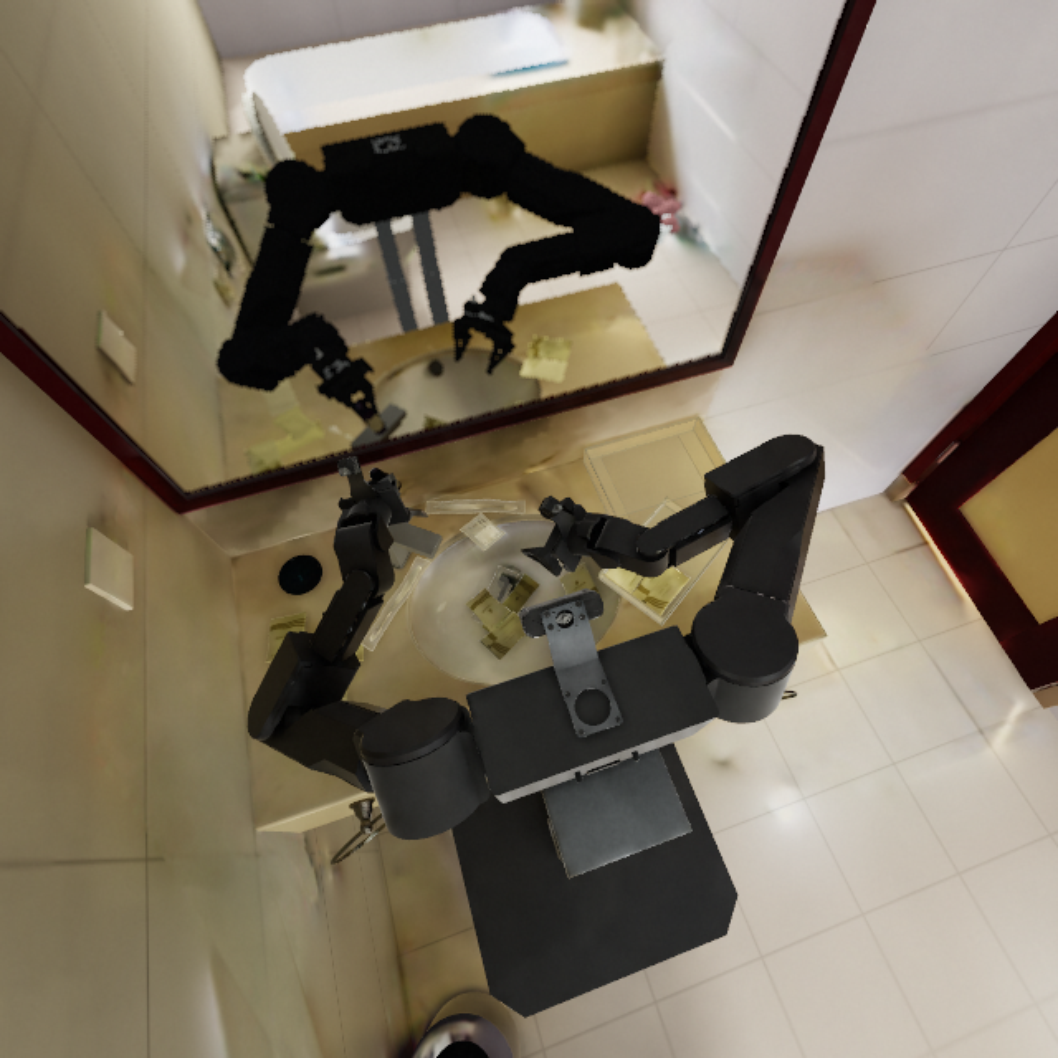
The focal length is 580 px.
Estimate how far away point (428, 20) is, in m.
0.559
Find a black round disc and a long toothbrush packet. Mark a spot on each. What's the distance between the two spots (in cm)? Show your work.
Black round disc: at (295, 577), depth ≈ 117.8 cm
Long toothbrush packet: at (473, 505), depth ≈ 123.8 cm
Offset in the image plane ≈ 38.6 cm
Depth offset = 123.8 − 117.8 = 6.0 cm
Straight-line distance = √(offset in the image plane² + depth offset²) = √(38.6² + 6.0²) = 39.1 cm
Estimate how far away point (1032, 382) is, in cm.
156.8
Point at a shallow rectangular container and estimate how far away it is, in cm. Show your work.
Position in the image: (673, 463)
Edge pixels: (595, 490), (713, 440)
Size in pixels = √((713 − 595)² + (490 − 440)²) = 128 px
Real size ≈ 28.1 cm
Depth = focal length × real size ÷ size in pixels = 580 × 28.1 ÷ 128 = 127.3 cm
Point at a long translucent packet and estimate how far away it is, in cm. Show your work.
Position in the image: (412, 579)
Edge pixels: (365, 647), (424, 558)
Size in pixels = √((424 − 365)² + (647 − 558)²) = 107 px
Real size ≈ 20.9 cm
Depth = focal length × real size ÷ size in pixels = 580 × 20.9 ÷ 107 = 113.3 cm
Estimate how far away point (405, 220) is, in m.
0.717
